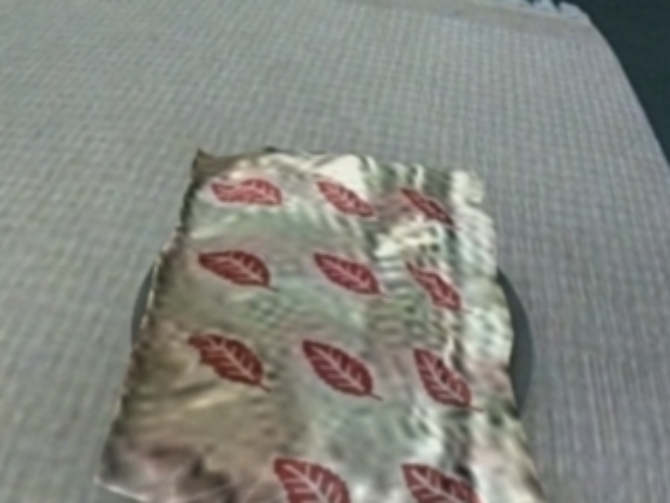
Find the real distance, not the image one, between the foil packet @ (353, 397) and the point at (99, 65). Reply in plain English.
The foil packet @ (353, 397) and the point at (99, 65) sit about 33.6 cm from each other.

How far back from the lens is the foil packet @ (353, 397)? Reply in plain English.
Seen from the camera, the foil packet @ (353, 397) lies at a depth of 19.3 cm.

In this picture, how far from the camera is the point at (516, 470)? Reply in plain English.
The distance from the camera to the point at (516, 470) is 18.2 cm.

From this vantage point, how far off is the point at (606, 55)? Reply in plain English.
The camera's distance to the point at (606, 55) comes out to 53.3 cm.

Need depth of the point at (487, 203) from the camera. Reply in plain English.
The point at (487, 203) has a depth from the camera of 36.9 cm.

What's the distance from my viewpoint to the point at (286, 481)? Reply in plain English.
Looking through the camera, the point at (286, 481) is about 17.1 cm away.

